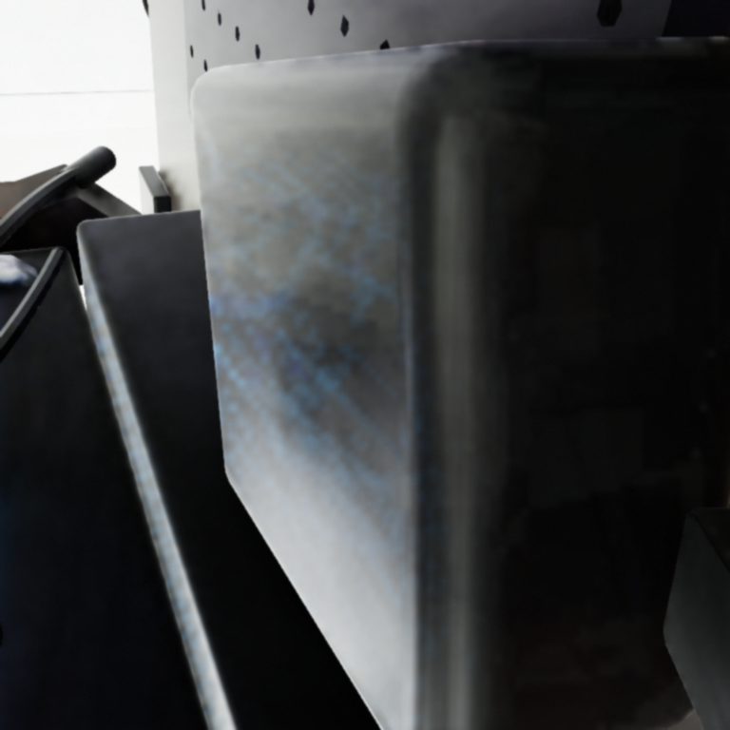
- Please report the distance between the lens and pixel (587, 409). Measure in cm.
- approximately 9.1cm
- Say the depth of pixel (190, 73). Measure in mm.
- approximately 379mm
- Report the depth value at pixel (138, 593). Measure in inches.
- approximately 8.9in
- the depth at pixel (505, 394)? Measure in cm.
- approximately 8.5cm
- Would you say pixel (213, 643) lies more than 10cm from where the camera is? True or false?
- true
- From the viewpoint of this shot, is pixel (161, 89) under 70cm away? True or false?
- true
